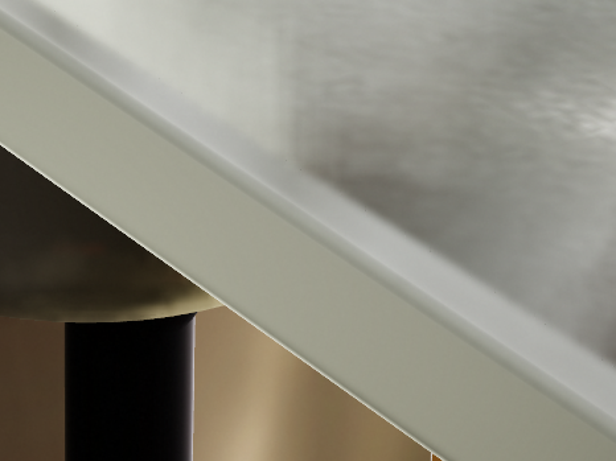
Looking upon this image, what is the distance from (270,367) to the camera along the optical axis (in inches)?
58.11

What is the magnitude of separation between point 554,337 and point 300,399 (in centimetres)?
108.2

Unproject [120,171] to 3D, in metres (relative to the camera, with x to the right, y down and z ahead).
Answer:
(-0.023, -0.007, 0.465)

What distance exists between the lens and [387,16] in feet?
1.583

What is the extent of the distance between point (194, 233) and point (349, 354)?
31mm

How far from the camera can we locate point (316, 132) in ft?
1.489

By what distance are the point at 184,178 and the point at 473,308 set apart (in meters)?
0.050

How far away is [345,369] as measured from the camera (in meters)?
0.435

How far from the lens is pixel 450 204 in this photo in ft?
1.440

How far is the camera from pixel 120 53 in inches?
18.55

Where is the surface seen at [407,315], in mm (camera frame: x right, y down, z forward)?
(11, 9, 422)

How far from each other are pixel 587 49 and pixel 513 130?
2.5 cm

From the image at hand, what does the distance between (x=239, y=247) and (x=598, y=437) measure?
64 millimetres

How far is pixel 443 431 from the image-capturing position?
0.422m

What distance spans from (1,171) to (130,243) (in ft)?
0.100

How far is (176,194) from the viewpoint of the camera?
456mm

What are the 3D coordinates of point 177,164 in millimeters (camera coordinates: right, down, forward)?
(-15, -8, 453)

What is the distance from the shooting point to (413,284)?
42.2 centimetres
